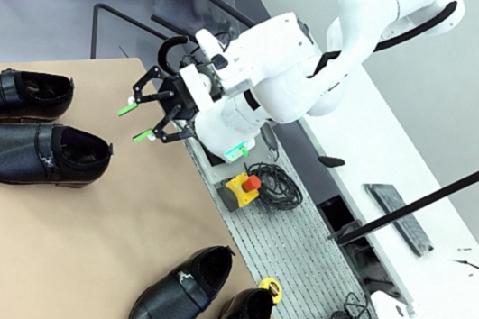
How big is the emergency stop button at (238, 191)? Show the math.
True size: about 11.1 cm
Endpoints: (223, 201), (258, 179)
Apparent size = sqrt((258 - 223)^2 + (201 - 179)^2) = 41 px
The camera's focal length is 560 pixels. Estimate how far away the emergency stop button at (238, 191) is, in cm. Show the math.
Depth = focal length * true size / apparent size = 560 * 11.1 / 41 = 151.6 cm
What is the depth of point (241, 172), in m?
1.563
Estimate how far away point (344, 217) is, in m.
2.499
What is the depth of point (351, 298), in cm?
163.1
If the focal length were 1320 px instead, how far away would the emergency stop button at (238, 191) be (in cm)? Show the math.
Depth = focal length * true size / apparent size = 1320 * 11.1 / 41 = 357.4 cm
